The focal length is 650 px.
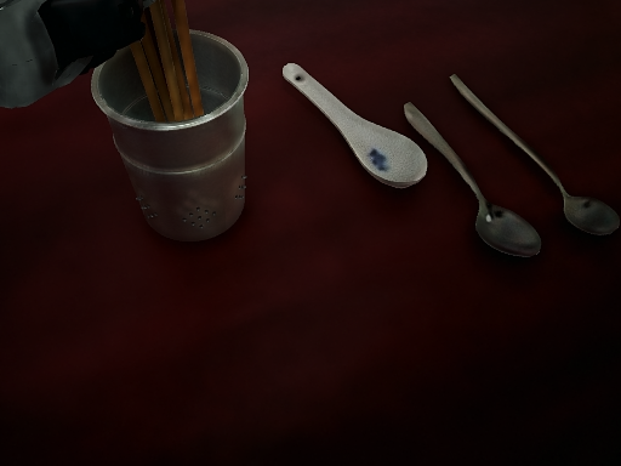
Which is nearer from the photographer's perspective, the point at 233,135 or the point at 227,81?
the point at 233,135

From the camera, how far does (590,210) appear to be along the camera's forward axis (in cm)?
44.7

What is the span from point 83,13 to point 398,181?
0.879ft

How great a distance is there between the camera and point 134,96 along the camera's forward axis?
0.400 meters

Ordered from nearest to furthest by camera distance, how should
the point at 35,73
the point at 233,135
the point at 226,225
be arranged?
the point at 35,73, the point at 233,135, the point at 226,225

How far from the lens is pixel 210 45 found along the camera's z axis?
384 mm

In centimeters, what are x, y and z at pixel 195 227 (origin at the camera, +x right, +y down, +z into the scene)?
(-7.2, -0.3, 41.0)

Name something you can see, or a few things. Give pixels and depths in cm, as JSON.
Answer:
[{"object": "metal spoon", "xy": [581, 217], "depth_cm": 44.5}, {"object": "white ceramic spoon", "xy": [406, 166], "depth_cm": 46.5}]

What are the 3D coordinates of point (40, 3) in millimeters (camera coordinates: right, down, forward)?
(-94, -80, 226)

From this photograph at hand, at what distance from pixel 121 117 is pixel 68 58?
0.090 m

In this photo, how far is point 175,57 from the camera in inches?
15.02

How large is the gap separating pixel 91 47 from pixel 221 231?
19.3 centimetres

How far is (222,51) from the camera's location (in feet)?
1.250

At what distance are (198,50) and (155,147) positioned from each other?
0.077 meters

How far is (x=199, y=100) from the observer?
370mm

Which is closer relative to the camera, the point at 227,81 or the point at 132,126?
the point at 132,126

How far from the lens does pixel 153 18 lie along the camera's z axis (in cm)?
36.3

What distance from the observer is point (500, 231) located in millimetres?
436
